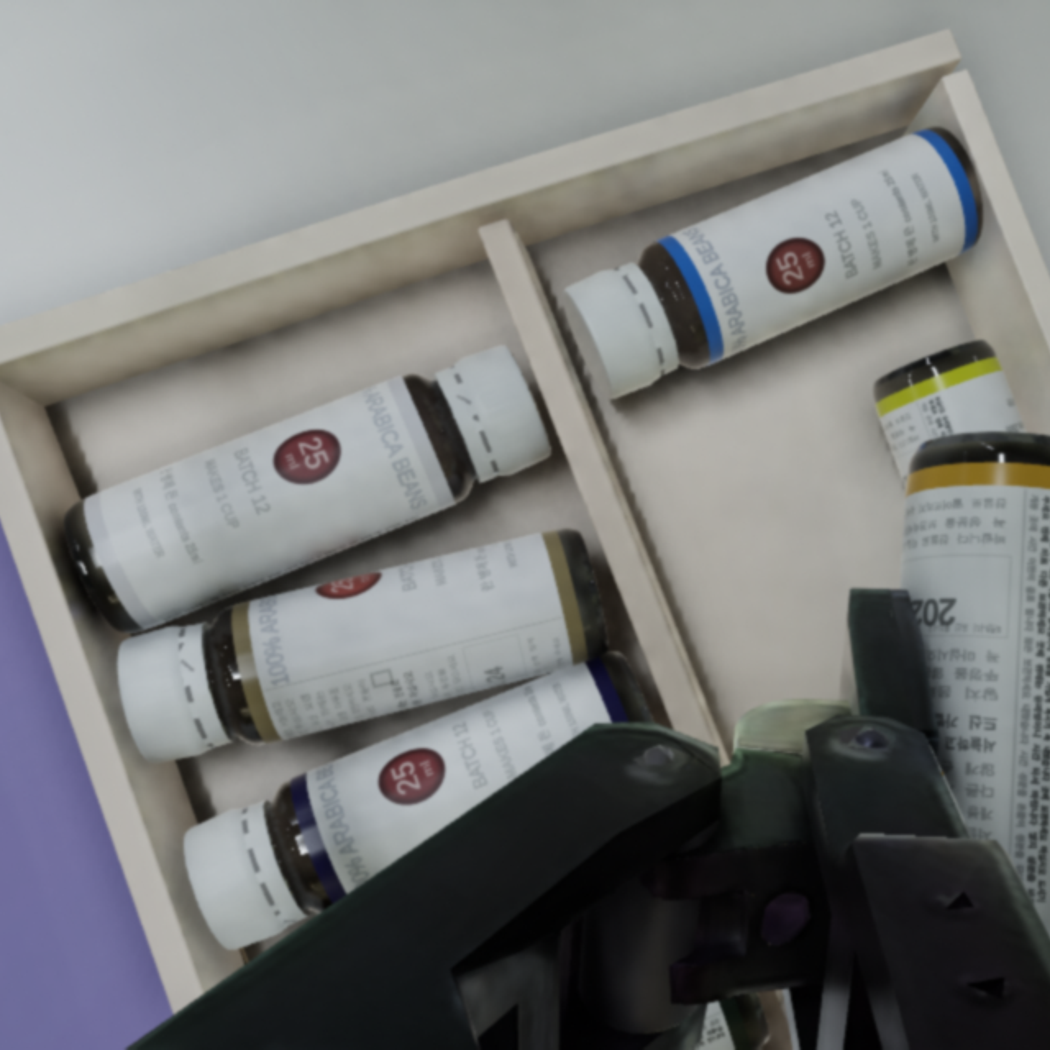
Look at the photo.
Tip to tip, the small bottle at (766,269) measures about 6.2 centimetres.
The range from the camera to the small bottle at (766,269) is 24.8 centimetres.
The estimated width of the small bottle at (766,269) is 2.4 centimetres.
